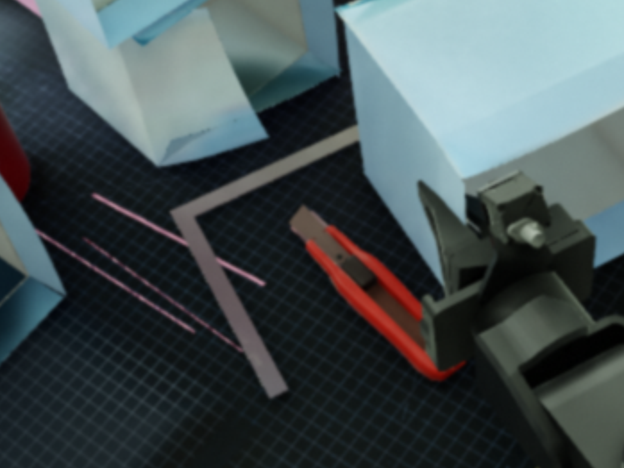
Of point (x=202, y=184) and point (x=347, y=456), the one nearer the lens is point (x=347, y=456).
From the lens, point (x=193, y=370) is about 0.795 meters away.
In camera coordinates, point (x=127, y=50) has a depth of 0.792 meters.
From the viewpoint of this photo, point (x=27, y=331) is 0.820 meters away.
